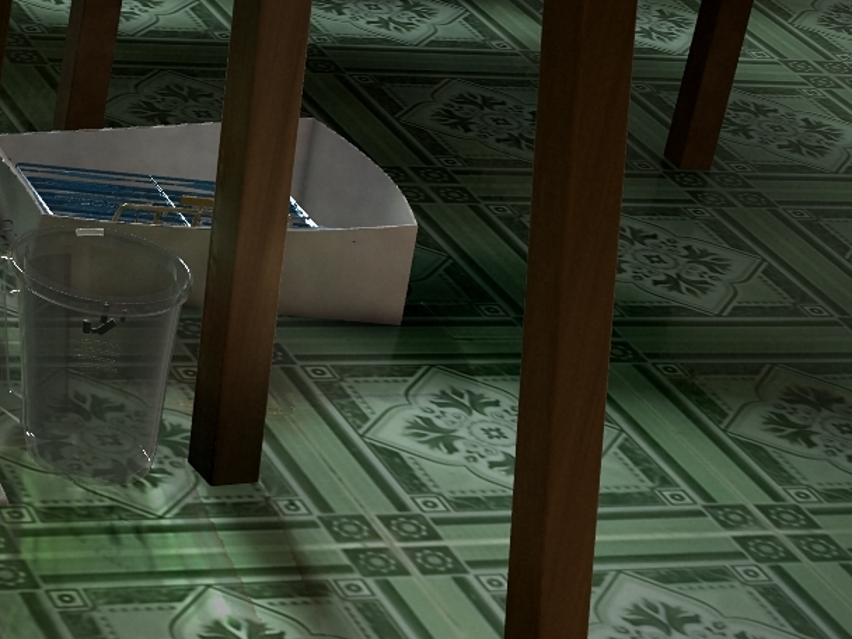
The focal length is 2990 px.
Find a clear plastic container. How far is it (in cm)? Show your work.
Pixel: (101, 282)
Edge pixels: (44, 470), (100, 225)
Apparent span = √((100 − 44)² + (470 − 225)²) = 251 px
Real span ≈ 18.5 cm
Depth = focal length × real span / apparent span = 2990 × 18.5 / 251 = 220.4 cm
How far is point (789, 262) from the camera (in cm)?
275.7
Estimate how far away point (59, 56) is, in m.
2.940
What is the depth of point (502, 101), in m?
3.032
